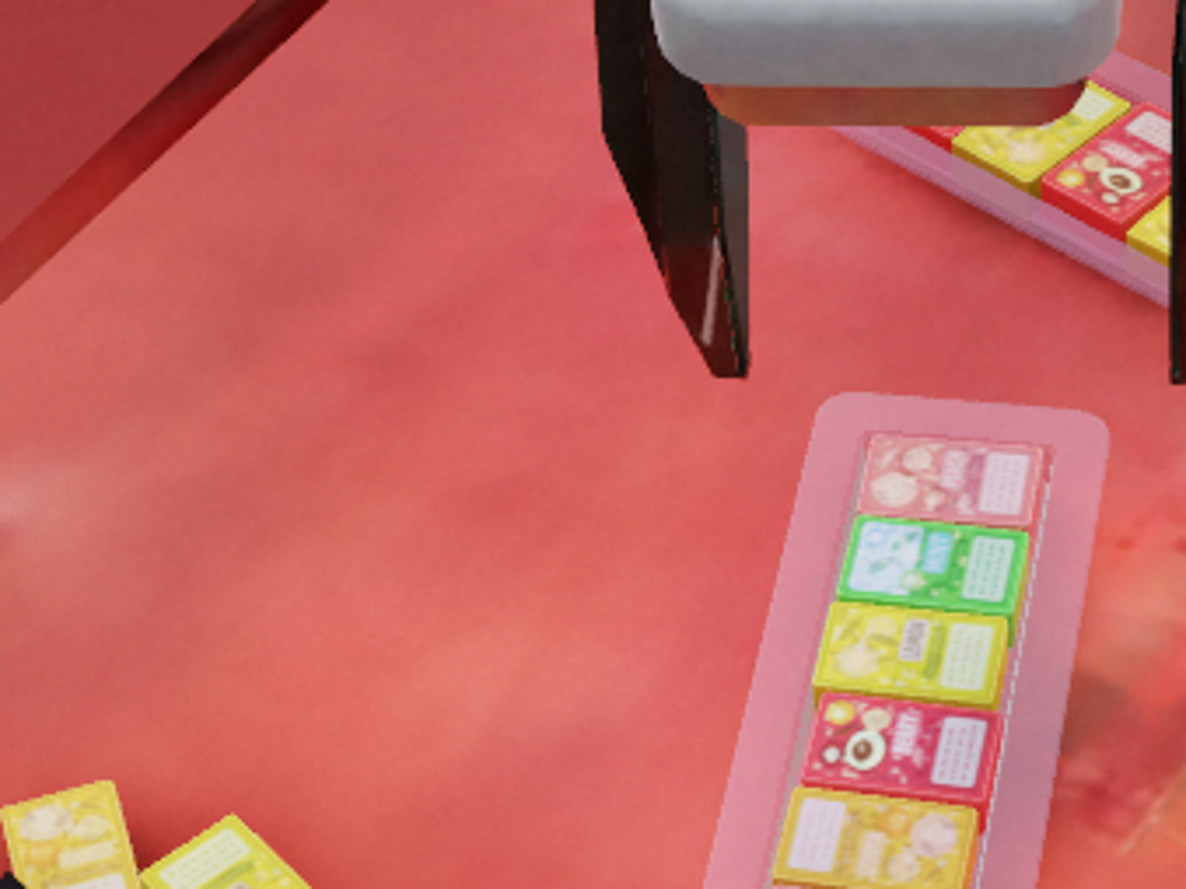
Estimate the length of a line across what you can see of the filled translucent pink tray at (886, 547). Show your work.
Actual span ≈ 4.3 cm
Edge pixels: (735, 755), (1049, 807)
Apparent span = √((1049 - 735)² + (807 - 755)²) = 318 px
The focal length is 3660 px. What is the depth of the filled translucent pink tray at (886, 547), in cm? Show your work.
Depth = focal length × actual span / apparent span = 3660 × 4.3 / 318 = 49.5 cm
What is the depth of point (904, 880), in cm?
48.2
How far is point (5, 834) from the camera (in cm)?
50.7
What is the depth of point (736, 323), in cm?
49.5
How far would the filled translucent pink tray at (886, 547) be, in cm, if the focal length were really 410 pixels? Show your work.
Depth = focal length × actual span / apparent span = 410 × 4.3 / 318 = 5.5 cm
